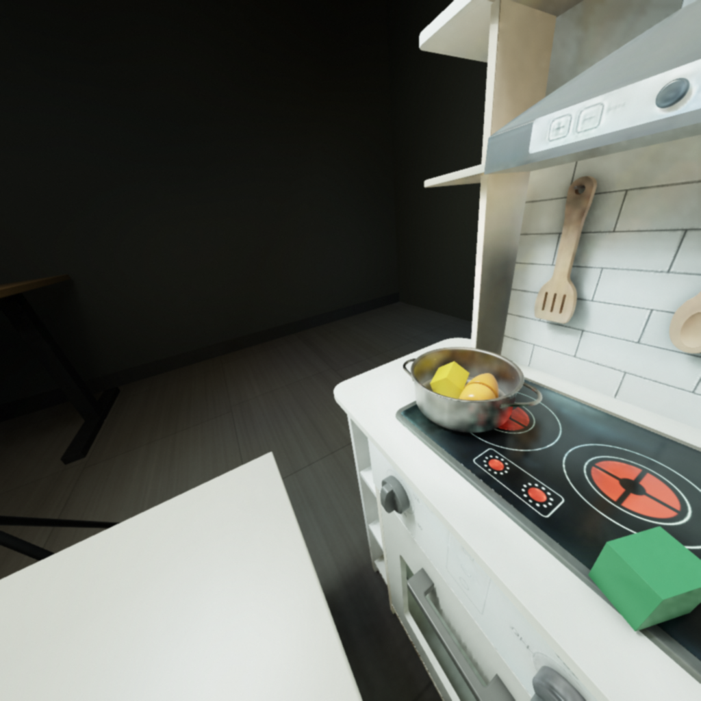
Q: Determine whether the green block seen at (630, 574) or the wooden slotted spatula seen at (554, 308) is closer to the camera.
A: the green block
Q: Determine whether the silver metal pot seen at (497, 416) or the spot at pixel (517, 630) is closer to the camera.
A: the spot at pixel (517, 630)
Q: Determine whether the oven door seen at (422, 587) or the spot at pixel (191, 495) is closer to the camera.
A: the oven door seen at (422, 587)
Q: Determine whether the spot at pixel (263, 412) or the spot at pixel (225, 611) is closer to the camera.
A: the spot at pixel (225, 611)
